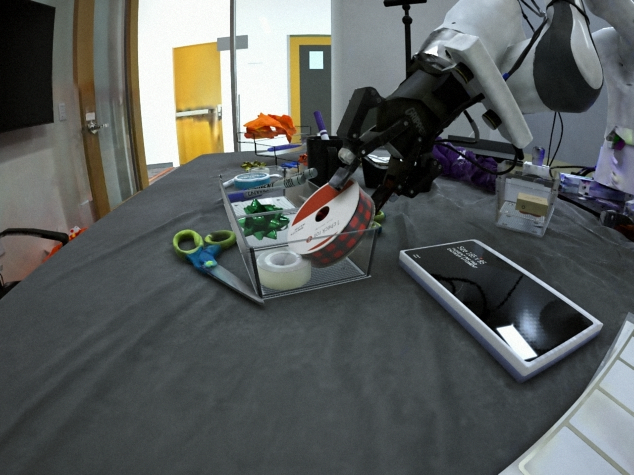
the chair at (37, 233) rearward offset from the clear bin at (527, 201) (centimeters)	35.4
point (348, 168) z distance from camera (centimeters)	31.5
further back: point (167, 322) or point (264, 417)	point (167, 322)
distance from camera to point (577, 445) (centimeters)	11.8
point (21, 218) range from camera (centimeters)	126.8
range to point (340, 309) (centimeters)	27.4
